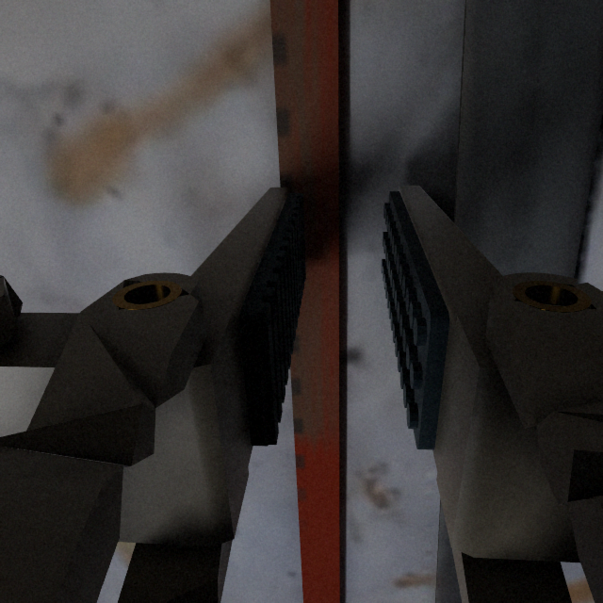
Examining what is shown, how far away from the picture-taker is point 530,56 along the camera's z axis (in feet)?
0.29

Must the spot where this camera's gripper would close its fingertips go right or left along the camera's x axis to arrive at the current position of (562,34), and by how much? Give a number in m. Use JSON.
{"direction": "right", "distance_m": 0.038}

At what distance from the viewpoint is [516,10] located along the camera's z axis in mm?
87

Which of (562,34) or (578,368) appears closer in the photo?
(578,368)

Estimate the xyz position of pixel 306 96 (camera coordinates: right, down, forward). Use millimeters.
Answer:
(1, -40, 96)

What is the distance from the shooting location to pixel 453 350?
0.161 ft

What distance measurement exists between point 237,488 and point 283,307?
0.080 ft

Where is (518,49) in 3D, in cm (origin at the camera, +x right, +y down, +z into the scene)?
(4.0, -4.6, 9.0)

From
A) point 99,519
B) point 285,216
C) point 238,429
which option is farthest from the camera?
point 285,216

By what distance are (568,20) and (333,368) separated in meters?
0.09

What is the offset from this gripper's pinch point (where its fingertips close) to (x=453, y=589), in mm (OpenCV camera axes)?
(40, 106, 55)

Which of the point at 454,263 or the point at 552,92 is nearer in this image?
the point at 454,263

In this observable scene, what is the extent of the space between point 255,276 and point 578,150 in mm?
75

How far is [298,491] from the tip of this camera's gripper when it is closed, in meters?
0.08

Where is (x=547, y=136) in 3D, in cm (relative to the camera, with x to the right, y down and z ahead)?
(4.8, -3.2, 9.6)

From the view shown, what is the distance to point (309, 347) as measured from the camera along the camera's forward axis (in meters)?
0.12

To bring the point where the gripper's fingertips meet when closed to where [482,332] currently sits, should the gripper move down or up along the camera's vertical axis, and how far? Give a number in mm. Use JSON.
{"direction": "down", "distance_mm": 16}

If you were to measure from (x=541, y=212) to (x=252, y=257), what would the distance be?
6.9cm

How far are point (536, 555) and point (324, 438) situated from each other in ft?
0.29

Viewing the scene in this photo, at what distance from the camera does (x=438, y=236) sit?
0.233 feet

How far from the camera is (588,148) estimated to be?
0.10m

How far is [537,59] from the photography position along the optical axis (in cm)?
9.0

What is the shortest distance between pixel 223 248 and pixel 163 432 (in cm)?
3.2

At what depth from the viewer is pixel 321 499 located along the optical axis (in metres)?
0.14

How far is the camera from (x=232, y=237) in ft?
0.24

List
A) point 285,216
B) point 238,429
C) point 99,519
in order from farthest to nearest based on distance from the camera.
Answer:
point 285,216 → point 238,429 → point 99,519
